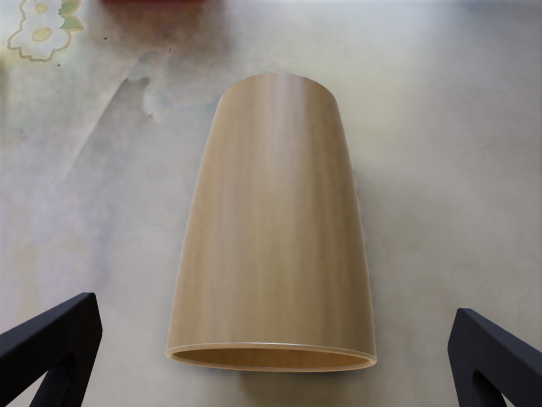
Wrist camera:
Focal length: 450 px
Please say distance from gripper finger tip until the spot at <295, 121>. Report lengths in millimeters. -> 74
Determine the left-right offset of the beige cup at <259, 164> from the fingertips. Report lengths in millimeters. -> 7 left
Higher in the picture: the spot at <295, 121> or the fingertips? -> The spot at <295, 121>.
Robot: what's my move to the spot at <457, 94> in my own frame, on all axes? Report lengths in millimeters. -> 88 right, 21 up and 144 forward
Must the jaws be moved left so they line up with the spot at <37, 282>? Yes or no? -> Yes.
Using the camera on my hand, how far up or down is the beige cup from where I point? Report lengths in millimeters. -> 21 up
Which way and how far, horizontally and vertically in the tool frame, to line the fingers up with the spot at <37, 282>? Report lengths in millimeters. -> 105 left and 43 down
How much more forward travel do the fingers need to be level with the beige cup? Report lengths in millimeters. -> 50
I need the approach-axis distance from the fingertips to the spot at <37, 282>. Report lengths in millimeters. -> 66
